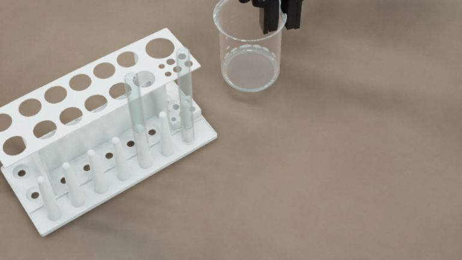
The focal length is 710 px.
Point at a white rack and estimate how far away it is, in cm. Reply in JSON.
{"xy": [85, 135], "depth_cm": 77.3}
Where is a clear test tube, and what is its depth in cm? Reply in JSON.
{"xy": [184, 114], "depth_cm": 75.6}
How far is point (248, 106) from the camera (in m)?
0.84
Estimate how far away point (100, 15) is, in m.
0.93
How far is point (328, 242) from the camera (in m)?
0.73
